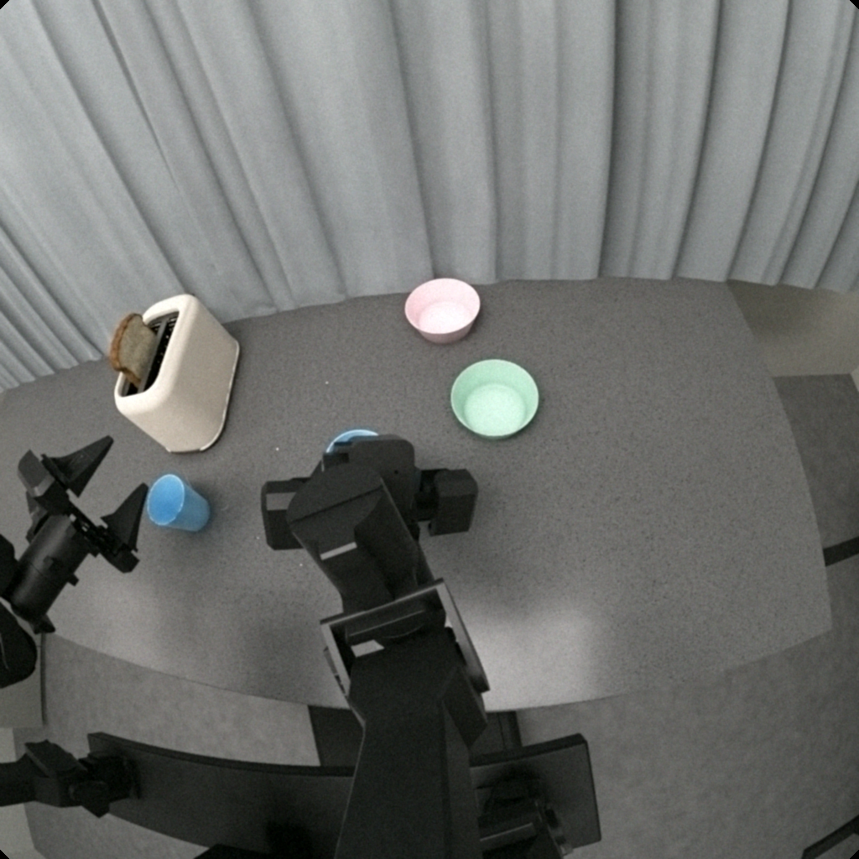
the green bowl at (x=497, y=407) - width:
11 centimeters
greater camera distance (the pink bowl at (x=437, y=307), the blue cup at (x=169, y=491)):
the pink bowl
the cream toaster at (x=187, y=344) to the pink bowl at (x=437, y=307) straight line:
41 centimeters
